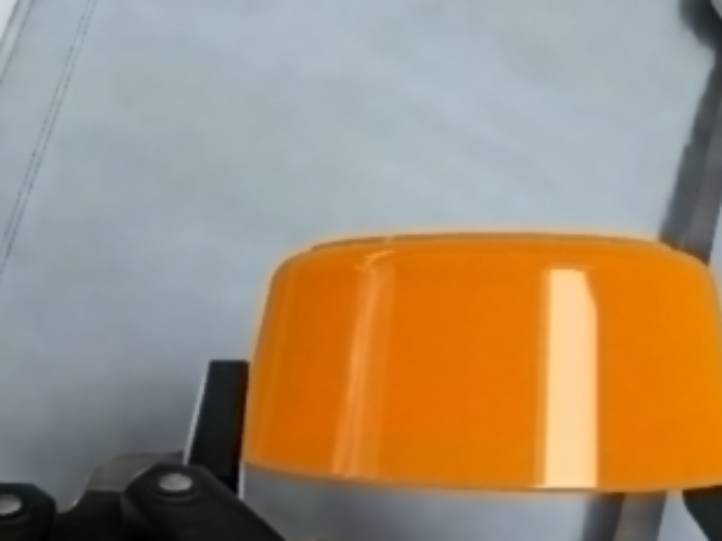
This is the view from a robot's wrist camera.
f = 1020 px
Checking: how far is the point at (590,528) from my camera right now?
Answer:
Estimated at 23.8 centimetres.
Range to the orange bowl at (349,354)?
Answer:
12.8 centimetres or so.
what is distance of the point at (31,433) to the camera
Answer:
The point at (31,433) sits about 22.4 centimetres away.
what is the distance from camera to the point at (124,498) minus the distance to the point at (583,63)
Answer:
Around -23.3 centimetres, I think.
